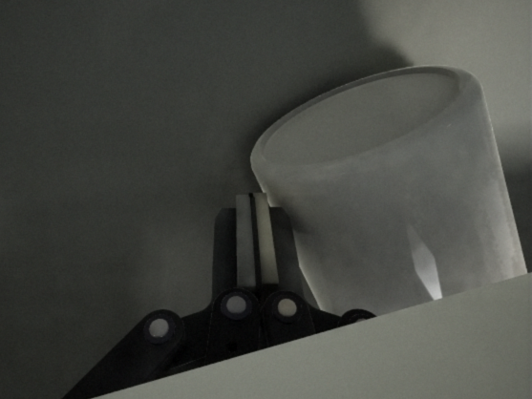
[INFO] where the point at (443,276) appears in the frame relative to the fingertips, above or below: below
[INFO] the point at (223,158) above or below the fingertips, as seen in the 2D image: above
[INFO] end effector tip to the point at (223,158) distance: 3.8 centimetres
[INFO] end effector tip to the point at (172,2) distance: 8.6 centimetres
